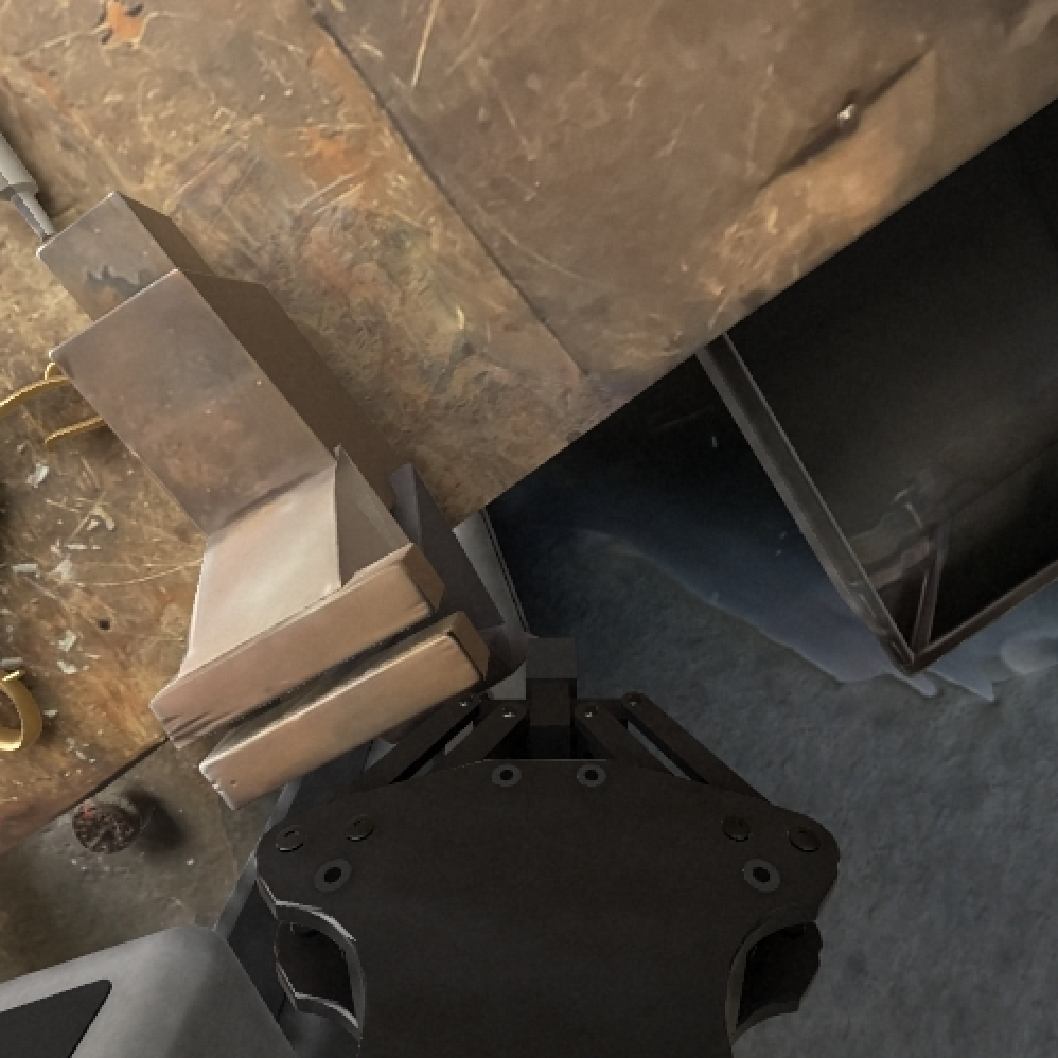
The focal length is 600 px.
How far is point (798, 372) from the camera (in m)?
0.501
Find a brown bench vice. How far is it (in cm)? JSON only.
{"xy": [289, 552], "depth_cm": 24.3}
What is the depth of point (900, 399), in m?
0.513
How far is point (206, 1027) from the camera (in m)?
0.369
